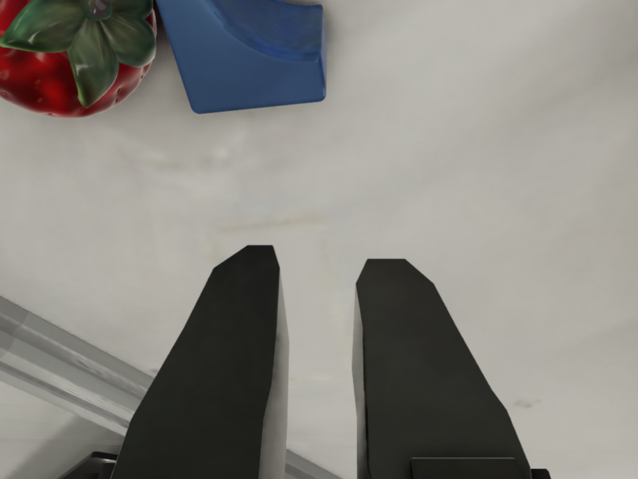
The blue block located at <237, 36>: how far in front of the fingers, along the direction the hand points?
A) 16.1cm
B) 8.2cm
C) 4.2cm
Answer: C)
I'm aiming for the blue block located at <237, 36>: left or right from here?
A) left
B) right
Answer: A)
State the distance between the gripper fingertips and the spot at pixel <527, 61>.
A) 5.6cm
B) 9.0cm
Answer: B)
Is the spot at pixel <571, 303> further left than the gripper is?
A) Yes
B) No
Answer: B)
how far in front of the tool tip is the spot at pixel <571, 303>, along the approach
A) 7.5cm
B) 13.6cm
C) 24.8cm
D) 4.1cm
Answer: A)
